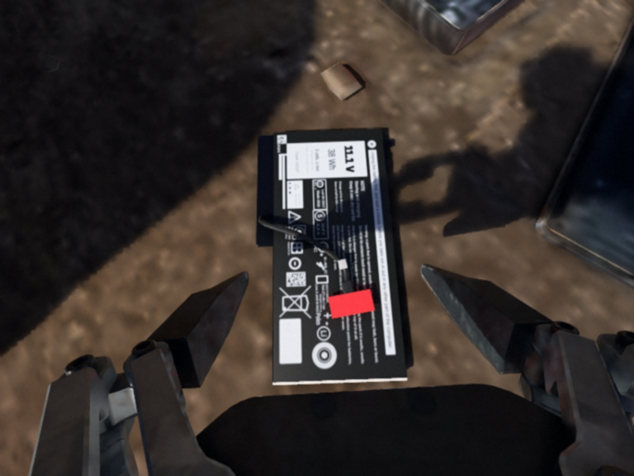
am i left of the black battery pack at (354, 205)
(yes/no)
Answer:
yes
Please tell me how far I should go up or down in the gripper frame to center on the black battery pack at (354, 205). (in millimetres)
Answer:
up: 32 mm
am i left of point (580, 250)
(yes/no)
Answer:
yes
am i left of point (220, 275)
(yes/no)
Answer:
no
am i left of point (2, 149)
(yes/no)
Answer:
no
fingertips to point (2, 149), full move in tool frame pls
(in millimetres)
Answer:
left: 264 mm, up: 72 mm, forward: 65 mm
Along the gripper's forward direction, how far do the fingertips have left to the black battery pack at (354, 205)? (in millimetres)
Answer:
30 mm
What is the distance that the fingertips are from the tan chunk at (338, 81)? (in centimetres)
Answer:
14.9 cm
